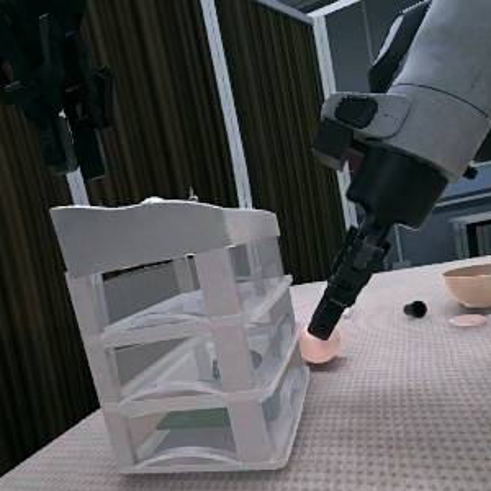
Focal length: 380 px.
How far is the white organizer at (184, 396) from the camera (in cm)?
31.0
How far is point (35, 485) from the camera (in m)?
0.36
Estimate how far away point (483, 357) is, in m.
0.43
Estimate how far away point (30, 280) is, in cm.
92.9
